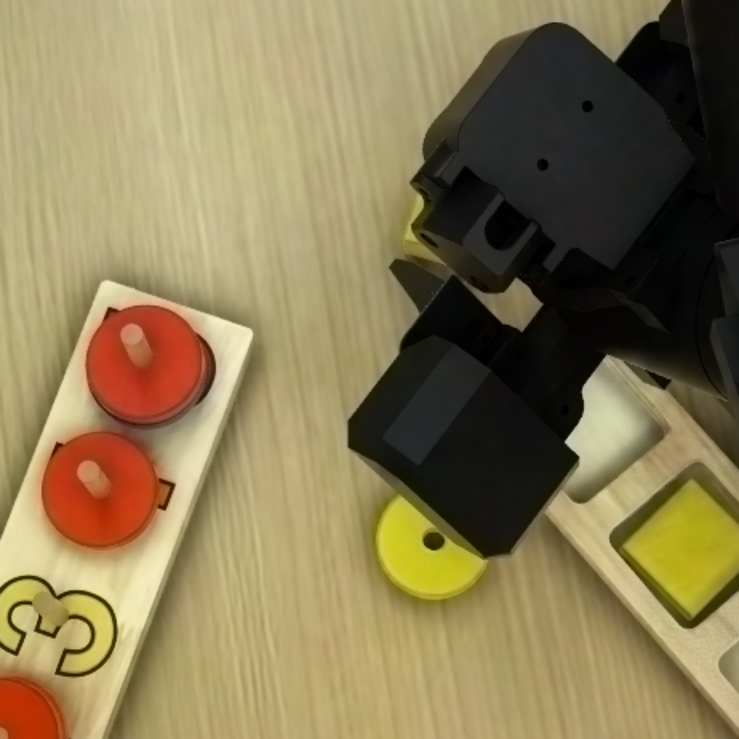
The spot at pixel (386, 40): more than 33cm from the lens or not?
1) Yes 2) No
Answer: 1)
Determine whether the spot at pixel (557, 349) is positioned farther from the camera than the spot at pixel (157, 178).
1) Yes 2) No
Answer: 2)
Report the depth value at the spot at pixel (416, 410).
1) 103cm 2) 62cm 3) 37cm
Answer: 2)
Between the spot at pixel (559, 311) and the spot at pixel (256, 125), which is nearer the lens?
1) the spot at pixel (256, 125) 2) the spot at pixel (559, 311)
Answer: 2)
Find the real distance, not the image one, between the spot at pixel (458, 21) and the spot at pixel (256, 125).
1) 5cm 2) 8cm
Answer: 2)
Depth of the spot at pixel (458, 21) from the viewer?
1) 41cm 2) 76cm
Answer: 2)
